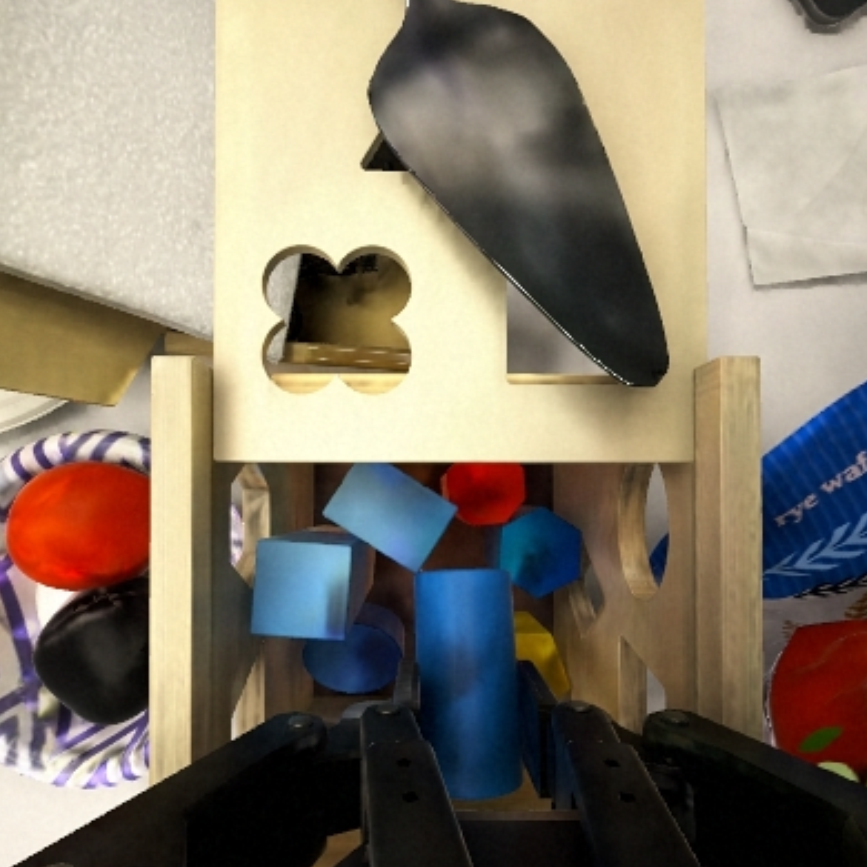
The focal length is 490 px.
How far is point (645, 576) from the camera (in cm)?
16.4
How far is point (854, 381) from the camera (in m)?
0.26
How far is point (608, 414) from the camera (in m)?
0.12
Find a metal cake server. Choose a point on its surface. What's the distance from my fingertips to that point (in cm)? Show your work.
Where the fingertips would meet: at (465, 693), depth ≈ 15.3 cm
Metal cake server: at (501, 176), depth ≈ 11.5 cm
Ahead = object depth - fingertip depth = 11.5 - 15.3 = -3.8 cm
Right of the fingertips ≈ 0.5 cm
Down from the fingertips ≈ -13.6 cm
Straight-line distance = sqrt(ahead^2 + right^2 + down^2) = sqrt((-3.8)^2 + 0.5^2 + (-13.6)^2) = 14.1 cm
